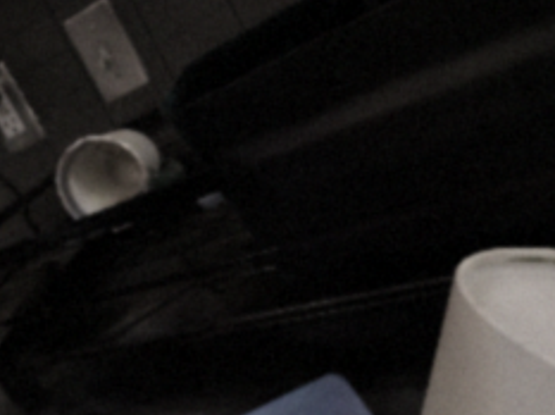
Input: Which is farther out, the spot at pixel (449, 277) or the black dish rack at pixel (215, 306)?
Output: black dish rack at pixel (215, 306)
Input: How far is the black dish rack at pixel (215, 306) located from the spot at pixel (449, 277) in m? Digits only.
Output: 0.149
Input: If I'm looking through this camera, how far away is the spot at pixel (29, 48) in m? Digits only.
Output: 0.412
Input: How much more remote from the camera is the spot at pixel (210, 1) than the spot at pixel (549, 13) in m? Digits only.
Output: 0.296
Input: Find the real distance, not the image one, between the spot at pixel (29, 48) and the spot at pixel (549, 13). I need it in m. Digits only.
Output: 0.496
Input: distance from the spot at pixel (513, 163) to the spot at pixel (484, 144) in m? Digits only.
Output: 0.011
